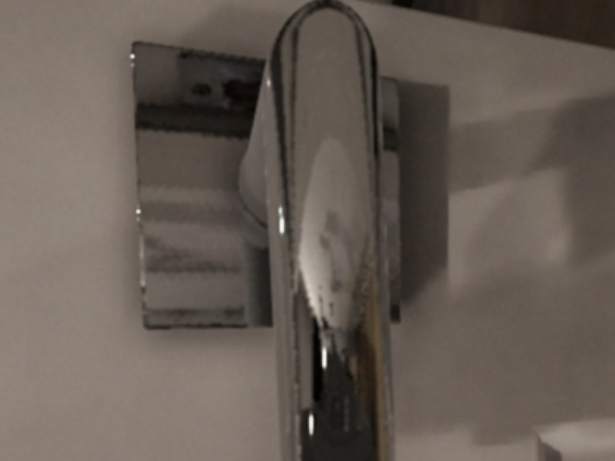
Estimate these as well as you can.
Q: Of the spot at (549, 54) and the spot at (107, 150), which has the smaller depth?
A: spot at (107, 150)
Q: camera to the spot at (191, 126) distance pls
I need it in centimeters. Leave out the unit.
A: 11.5
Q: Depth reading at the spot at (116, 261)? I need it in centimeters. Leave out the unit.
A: 11.5
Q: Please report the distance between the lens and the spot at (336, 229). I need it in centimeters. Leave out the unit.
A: 5.9
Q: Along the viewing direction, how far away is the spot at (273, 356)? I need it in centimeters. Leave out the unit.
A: 11.6
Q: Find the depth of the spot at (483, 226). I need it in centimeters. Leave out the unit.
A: 13.6
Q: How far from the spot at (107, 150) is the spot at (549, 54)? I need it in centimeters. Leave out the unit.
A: 13.8
